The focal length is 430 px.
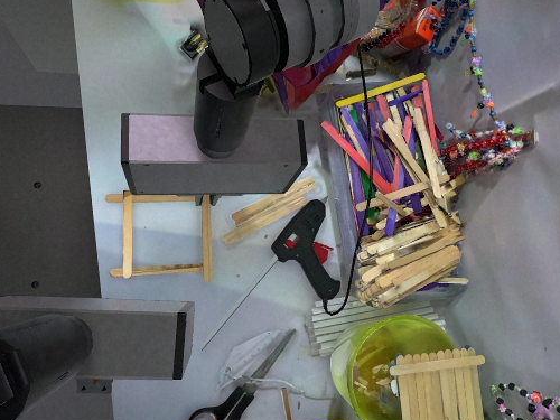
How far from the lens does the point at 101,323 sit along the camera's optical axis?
0.281m

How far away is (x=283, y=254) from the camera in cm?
54.6

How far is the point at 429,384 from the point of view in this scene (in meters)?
0.480

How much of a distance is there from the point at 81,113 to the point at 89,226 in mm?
227

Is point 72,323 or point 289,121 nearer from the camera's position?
point 72,323

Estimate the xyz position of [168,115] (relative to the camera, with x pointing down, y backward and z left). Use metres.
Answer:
(-0.078, -0.352, 0.092)

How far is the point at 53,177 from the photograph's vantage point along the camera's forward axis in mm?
822

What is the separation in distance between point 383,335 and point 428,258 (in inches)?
5.11

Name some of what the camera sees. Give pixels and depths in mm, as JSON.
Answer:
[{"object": "wooden popsicle stick", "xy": [207, 235], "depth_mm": 506}, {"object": "white flat angular sheet", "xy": [240, 357], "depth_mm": 533}, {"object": "orange box", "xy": [412, 38], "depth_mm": 564}, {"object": "black hot glue gun", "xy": [310, 220], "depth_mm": 559}]

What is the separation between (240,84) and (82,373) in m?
0.208

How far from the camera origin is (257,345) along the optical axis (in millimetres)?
540

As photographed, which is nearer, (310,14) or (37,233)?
(310,14)

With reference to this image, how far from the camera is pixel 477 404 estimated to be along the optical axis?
49.2cm

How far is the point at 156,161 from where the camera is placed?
339 mm

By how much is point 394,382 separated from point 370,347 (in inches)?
3.78

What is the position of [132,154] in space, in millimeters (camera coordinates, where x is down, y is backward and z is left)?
(-44, -337, 116)

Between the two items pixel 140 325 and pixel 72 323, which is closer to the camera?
pixel 72 323

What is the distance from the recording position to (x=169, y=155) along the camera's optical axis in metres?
0.343
